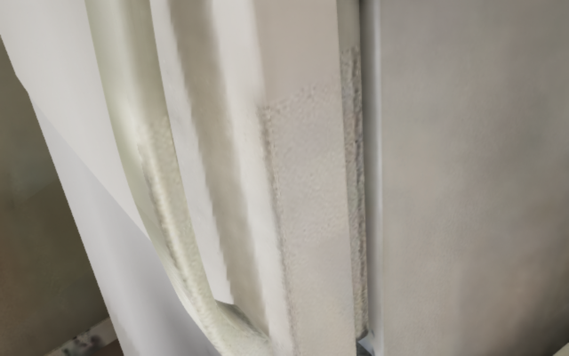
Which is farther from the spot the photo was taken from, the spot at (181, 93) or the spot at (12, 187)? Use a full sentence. Between the spot at (181, 93) and the spot at (12, 187), the one lying at greater depth is the spot at (12, 187).
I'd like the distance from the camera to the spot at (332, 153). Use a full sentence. Along the camera's viewing axis, the spot at (332, 153) is 308 mm out.
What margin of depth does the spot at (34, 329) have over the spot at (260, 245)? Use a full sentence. The range offset of the spot at (34, 329) beyond the spot at (260, 245) is 1292 mm.
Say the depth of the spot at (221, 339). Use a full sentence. The spot at (221, 339) appears at a camera distance of 361 mm.
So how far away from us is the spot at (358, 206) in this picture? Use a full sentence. The distance from the camera to the spot at (358, 206) is 362 mm.
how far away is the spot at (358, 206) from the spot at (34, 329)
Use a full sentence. Taking depth into account, the spot at (34, 329) and the spot at (358, 206) are 1505 mm apart.
